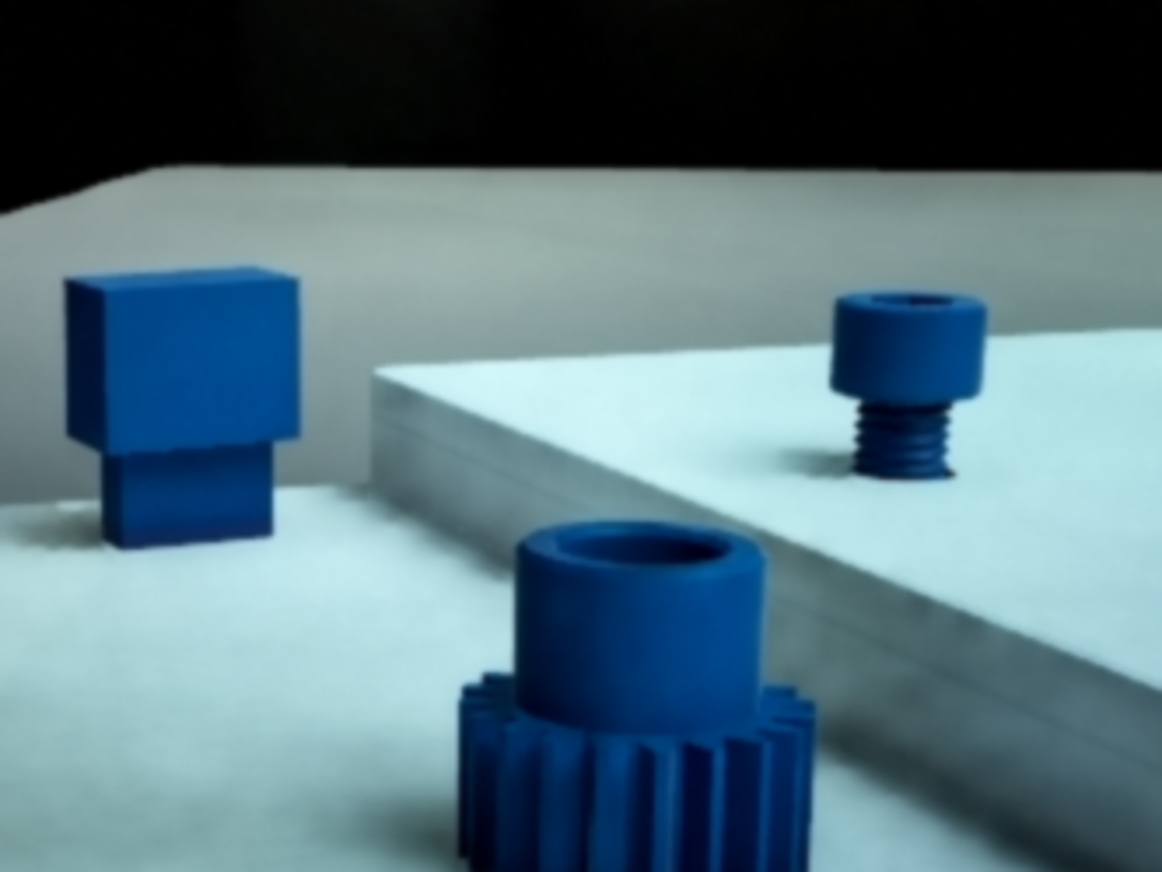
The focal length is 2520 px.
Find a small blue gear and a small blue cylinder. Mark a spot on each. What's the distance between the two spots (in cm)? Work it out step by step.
Small blue gear: at (621, 796), depth ~ 15.2 cm
Small blue cylinder: at (908, 376), depth ~ 21.1 cm
Offset across the image ~ 4.5 cm
Depth offset = 21.1 - 15.2 = 5.9 cm
Distance = sqrt(offset across the image**2 + depth offset**2) = sqrt(4.5**2 + 5.9**2) = 7.4 cm
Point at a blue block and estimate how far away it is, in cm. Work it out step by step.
Position in the image: (183, 400)
Edge pixels: (181, 270), (189, 545)
Span in pixels = sqrt((189 - 181)**2 + (545 - 270)**2) = 275 px
Physical span ~ 2.8 cm
Depth = focal length * physical span / span in pixels = 2520 * 2.8 / 275 = 25.7 cm
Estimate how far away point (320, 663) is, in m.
0.21
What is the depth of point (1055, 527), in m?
0.20
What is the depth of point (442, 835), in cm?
16.7
